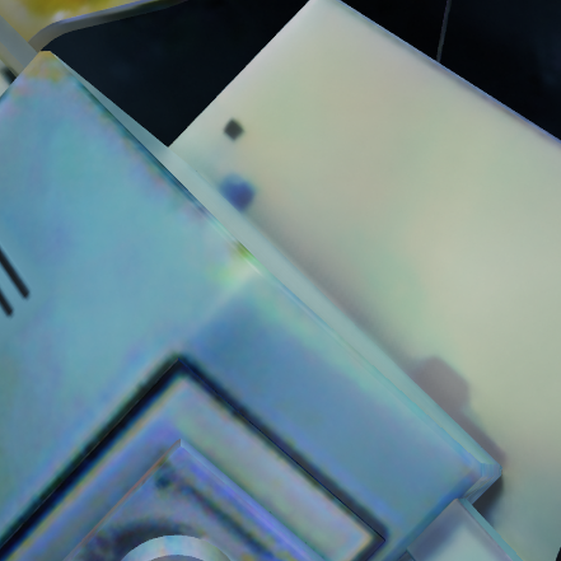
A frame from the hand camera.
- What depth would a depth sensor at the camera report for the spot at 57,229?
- approx. 17.3 centimeters
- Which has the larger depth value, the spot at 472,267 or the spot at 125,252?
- the spot at 472,267
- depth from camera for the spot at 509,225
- approx. 24.1 centimeters
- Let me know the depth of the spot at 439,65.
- approx. 26.2 centimeters
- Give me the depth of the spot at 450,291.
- approx. 24.2 centimeters
